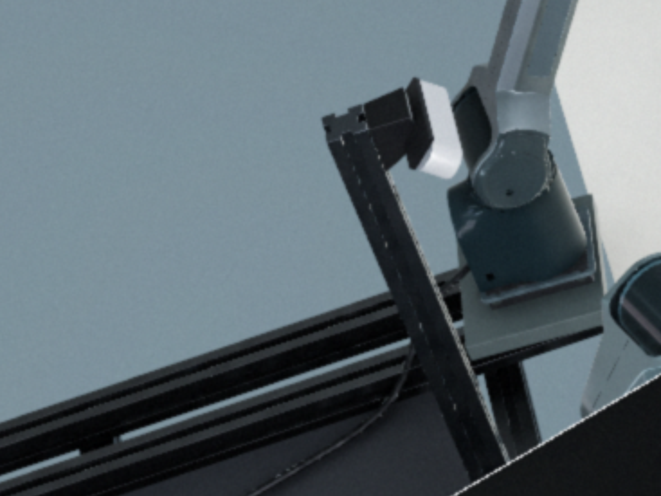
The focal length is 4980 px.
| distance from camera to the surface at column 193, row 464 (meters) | 4.02 |
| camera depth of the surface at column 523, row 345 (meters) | 3.97 |
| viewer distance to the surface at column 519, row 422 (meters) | 3.95 |
